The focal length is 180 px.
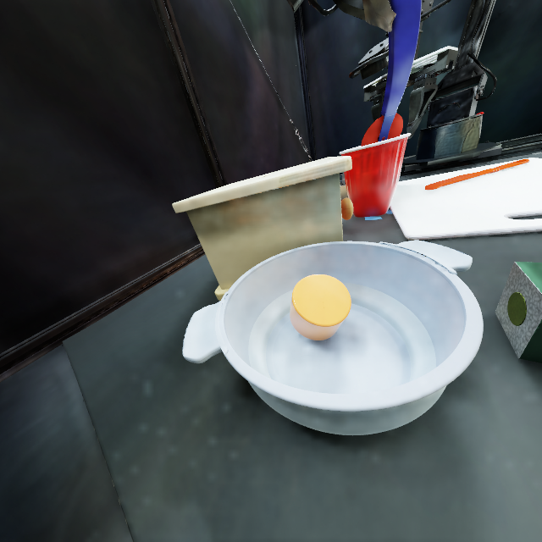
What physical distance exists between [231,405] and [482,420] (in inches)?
4.82

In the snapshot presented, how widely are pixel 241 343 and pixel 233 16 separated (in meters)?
0.703

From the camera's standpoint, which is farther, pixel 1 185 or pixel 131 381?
pixel 1 185

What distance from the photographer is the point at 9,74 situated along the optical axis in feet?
0.629

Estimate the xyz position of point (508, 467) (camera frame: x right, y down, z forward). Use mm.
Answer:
(90, 74, 70)

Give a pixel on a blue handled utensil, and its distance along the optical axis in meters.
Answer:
[399, 45], 0.201 meters

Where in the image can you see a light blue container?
(347, 373)

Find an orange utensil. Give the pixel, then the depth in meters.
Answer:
(457, 179), 0.361 meters

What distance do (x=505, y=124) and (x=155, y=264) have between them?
104.9 cm

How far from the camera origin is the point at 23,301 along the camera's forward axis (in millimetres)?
209

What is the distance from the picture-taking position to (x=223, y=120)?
42.2cm

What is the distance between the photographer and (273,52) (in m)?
0.557

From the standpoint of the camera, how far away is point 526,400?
3.29 inches

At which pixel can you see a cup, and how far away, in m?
(366, 179), 0.291 m

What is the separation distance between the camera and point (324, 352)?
125 millimetres

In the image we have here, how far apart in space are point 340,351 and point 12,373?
0.325m

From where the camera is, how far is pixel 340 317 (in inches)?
4.04

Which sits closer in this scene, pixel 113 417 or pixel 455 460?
pixel 455 460

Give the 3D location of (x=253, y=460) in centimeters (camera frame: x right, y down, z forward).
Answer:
(-0.8, 9.1, 8.9)

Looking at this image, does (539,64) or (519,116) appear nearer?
(539,64)

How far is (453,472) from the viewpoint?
7.2 cm
